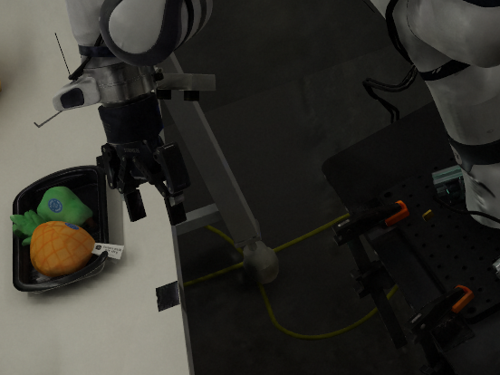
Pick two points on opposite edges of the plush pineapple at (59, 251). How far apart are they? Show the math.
Physical size: about 8.2 cm
Edges: (51, 276), (69, 223)
Size in the image = sqrt((69 - 51)^2 + (276 - 223)^2) = 56 px
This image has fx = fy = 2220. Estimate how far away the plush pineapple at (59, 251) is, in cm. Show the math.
Depth = focal length * physical size / size in the image = 2220 * 8.2 / 56 = 325.1 cm
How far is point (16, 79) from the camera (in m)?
3.660
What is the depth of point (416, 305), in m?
2.917
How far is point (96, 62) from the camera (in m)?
2.725
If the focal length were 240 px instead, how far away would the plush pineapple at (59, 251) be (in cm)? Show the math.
Depth = focal length * physical size / size in the image = 240 * 8.2 / 56 = 35.1 cm
